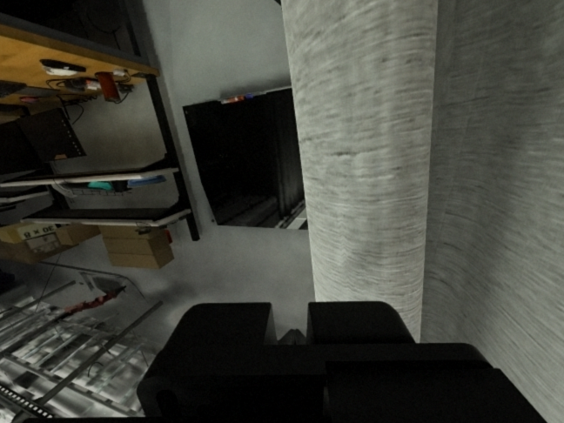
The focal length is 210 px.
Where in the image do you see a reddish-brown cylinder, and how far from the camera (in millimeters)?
(108, 81), 1309 millimeters

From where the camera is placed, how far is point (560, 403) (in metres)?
0.122

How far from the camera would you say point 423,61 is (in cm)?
9.5

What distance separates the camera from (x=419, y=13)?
0.291ft

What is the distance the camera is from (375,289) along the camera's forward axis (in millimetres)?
140

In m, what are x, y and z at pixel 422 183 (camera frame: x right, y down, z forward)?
(0.080, -0.016, 0.115)

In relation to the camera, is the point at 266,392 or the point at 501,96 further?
the point at 501,96

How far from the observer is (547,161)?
0.360 ft

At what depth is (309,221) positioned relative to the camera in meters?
0.185

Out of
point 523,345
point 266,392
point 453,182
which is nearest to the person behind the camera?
point 266,392

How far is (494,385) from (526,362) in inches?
7.52

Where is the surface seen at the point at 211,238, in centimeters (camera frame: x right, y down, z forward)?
(-59.5, 23.0, 184.3)

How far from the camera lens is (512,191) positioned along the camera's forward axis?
135 millimetres

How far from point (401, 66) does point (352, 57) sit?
0.024 metres

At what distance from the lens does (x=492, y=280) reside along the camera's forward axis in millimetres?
162

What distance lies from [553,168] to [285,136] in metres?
1.261

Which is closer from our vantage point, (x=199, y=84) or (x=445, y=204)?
(x=445, y=204)

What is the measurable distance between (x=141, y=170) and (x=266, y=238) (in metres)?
0.953
